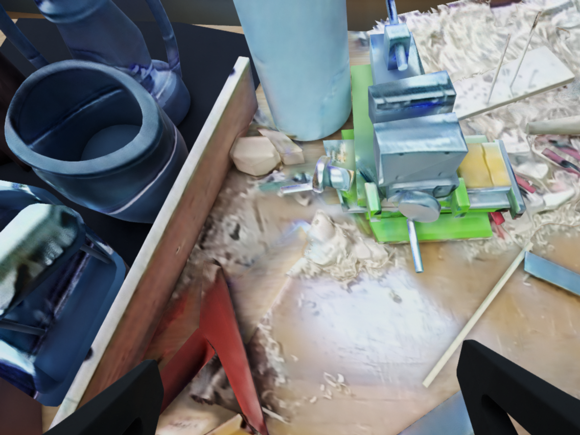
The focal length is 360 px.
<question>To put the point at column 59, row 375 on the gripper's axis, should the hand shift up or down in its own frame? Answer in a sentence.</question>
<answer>In gripper coordinates, the vertical direction toward the point at column 59, row 375 is down.</answer>
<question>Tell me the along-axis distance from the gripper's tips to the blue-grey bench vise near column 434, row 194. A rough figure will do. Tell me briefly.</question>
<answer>Looks like 26 cm.</answer>
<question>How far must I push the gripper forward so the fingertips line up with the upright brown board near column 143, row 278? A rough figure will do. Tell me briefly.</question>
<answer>20 cm.</answer>
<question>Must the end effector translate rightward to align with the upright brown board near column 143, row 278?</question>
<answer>no</answer>
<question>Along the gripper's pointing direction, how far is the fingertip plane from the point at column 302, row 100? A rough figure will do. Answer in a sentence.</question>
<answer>It's 37 cm.</answer>
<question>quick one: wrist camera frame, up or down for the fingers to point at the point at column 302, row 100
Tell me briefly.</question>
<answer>Direction: up.</answer>
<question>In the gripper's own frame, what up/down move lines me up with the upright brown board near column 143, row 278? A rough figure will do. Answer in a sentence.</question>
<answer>Move 10 cm down.</answer>
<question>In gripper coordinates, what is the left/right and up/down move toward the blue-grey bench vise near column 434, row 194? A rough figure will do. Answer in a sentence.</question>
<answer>The gripper should go 13 cm to the right and 4 cm down.</answer>
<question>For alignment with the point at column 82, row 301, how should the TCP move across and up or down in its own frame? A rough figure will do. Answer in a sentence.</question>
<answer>Aligning the claw with the point at column 82, row 301 in the gripper frame takes 21 cm to the left and 13 cm down.</answer>
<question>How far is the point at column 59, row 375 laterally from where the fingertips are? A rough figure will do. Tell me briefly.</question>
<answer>22 cm to the left, approximately.</answer>
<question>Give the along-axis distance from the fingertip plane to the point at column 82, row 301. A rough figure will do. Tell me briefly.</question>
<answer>22 cm or so.</answer>
